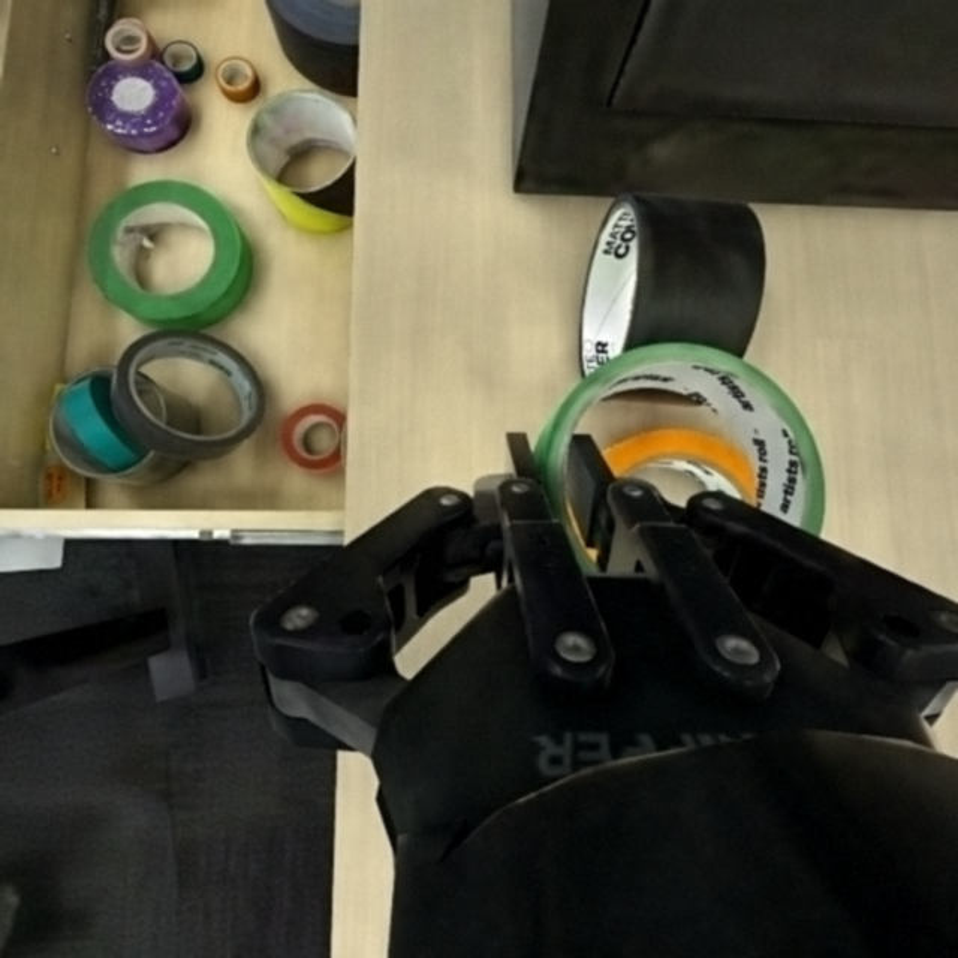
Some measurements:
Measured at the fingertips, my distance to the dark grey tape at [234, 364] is 315 millimeters.
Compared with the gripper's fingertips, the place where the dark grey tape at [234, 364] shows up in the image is higher.
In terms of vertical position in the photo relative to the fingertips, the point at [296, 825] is further down.
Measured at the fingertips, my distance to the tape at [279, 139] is 411 millimeters.
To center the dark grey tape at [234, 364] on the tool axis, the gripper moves 207 millimeters to the left and 28 millimeters down.
